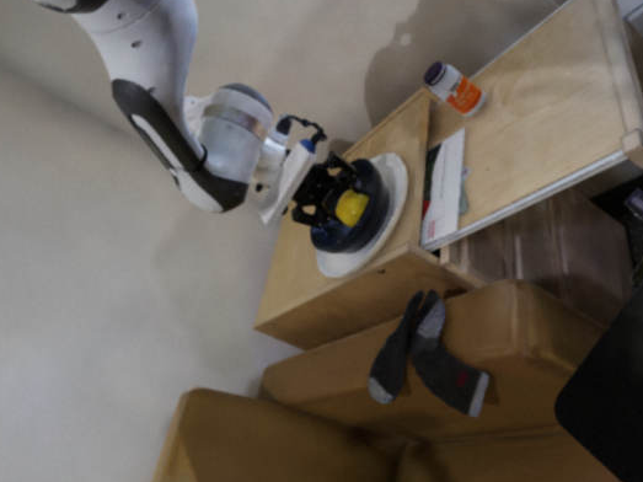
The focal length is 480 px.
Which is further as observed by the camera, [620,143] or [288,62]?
[288,62]

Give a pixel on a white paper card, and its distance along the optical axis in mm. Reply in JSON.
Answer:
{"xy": [439, 226], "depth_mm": 772}

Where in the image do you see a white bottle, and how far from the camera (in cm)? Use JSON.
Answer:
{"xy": [464, 90], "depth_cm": 81.1}

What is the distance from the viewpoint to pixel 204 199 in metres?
0.63

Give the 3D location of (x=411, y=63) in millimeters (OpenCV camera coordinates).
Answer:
(192, -383, 1043)

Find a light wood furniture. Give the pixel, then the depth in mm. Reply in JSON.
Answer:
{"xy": [546, 127], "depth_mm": 680}

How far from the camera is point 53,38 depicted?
113.8 centimetres

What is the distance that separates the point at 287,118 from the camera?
2.598ft

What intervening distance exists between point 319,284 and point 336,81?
0.48m

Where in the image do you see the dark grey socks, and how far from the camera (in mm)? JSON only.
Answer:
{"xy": [451, 381], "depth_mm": 630}

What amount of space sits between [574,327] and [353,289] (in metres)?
0.38

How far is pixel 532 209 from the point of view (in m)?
0.99

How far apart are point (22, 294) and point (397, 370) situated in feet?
2.90

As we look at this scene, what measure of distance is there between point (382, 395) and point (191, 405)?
1.393ft

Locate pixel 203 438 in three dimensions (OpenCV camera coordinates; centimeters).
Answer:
(-22.4, 37.4, 89.8)

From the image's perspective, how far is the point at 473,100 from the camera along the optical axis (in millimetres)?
821

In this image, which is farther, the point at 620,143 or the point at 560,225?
the point at 560,225

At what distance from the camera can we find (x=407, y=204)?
0.82m

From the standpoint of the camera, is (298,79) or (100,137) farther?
(100,137)

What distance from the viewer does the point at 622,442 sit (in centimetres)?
38.9

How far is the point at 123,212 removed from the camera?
128.2 cm
